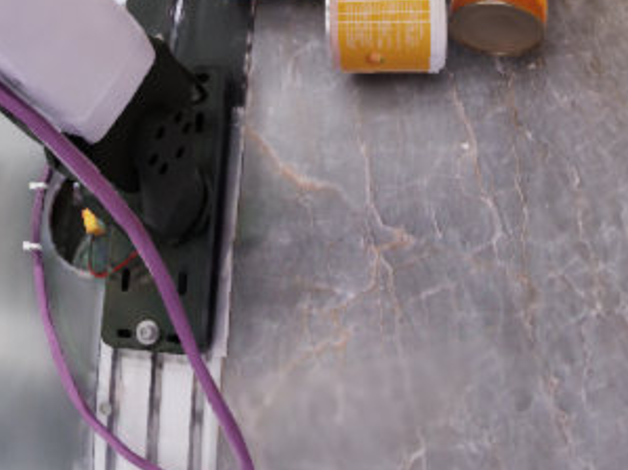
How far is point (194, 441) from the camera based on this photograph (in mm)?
368

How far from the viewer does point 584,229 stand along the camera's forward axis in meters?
0.36

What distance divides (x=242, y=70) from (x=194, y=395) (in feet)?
0.76

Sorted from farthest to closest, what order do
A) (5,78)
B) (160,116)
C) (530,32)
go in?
(530,32)
(160,116)
(5,78)

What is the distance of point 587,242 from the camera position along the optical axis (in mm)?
355

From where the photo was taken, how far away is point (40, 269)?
0.38 m

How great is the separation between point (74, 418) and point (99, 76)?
260 mm

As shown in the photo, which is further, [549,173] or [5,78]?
[549,173]

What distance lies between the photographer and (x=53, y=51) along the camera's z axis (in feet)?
0.62

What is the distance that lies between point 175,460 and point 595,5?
0.45 meters

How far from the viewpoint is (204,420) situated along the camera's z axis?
0.36 metres

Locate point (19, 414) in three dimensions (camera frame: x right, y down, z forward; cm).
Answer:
(-21.1, 13.6, 37.7)

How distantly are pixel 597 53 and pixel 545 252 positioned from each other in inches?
6.17

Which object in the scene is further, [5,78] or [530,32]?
[530,32]

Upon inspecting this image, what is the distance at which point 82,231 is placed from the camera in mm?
416

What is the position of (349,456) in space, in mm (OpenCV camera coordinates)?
(22, 140, 349)

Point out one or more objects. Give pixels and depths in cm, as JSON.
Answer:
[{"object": "small orange can", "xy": [372, 13], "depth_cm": 33.9}]

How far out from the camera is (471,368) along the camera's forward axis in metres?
0.35
